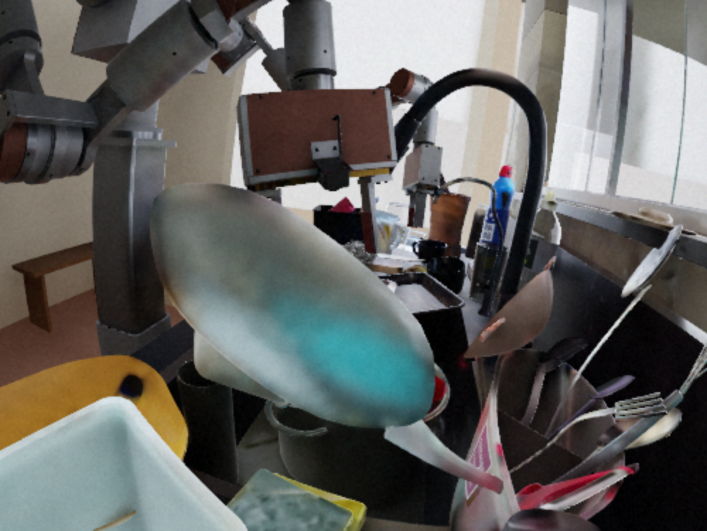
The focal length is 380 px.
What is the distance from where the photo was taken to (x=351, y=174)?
36.8 cm

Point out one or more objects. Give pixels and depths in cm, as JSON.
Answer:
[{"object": "gooseneck tap", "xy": [477, 77], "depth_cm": 42.5}, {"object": "dark utensil", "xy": [564, 347], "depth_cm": 30.9}, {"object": "large oval utensil", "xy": [202, 242], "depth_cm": 9.2}, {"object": "wire whisk", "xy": [670, 404], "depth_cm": 15.5}]

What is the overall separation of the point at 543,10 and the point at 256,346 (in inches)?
46.83

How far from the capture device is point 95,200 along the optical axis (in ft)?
2.187

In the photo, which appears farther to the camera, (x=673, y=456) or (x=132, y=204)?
(x=132, y=204)

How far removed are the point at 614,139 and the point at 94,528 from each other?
2.623 feet

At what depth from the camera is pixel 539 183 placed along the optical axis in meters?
0.417

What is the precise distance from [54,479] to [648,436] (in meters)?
0.349

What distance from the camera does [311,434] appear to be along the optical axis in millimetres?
341

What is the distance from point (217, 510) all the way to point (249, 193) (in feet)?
0.415

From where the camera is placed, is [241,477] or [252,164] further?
[241,477]

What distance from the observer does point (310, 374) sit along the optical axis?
95 mm

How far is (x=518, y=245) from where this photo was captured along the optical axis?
44.3 centimetres

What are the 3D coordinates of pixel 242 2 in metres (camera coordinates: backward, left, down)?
(-0.301, 0.117, -0.250)

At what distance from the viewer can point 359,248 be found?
2.924ft

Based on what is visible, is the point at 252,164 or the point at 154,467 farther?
the point at 252,164

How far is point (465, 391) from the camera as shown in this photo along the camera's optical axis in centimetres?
49.7

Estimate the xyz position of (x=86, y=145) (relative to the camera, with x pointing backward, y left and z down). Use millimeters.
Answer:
(-349, 308, -131)
